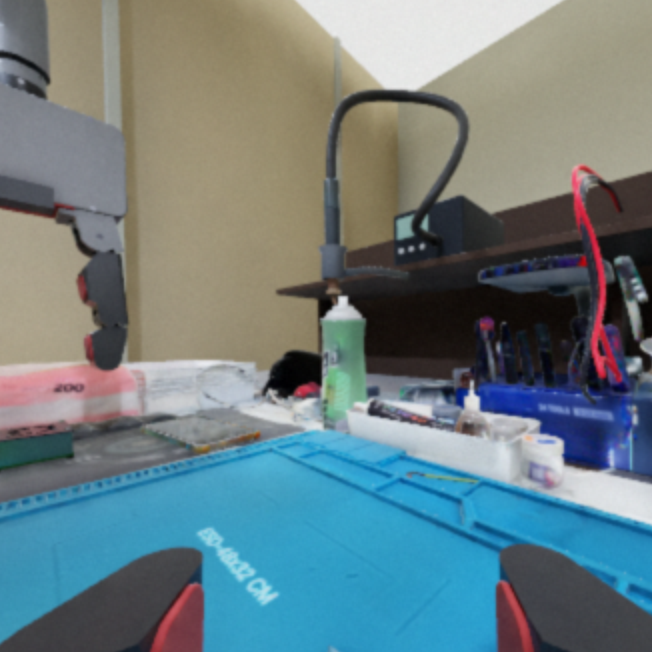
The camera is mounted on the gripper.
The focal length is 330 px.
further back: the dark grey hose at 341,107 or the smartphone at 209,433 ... the dark grey hose
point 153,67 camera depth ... 1.59 meters
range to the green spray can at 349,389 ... 0.46 meters
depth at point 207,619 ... 0.15 meters
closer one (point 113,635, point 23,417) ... point 113,635
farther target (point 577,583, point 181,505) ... point 181,505
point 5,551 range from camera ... 0.23 meters
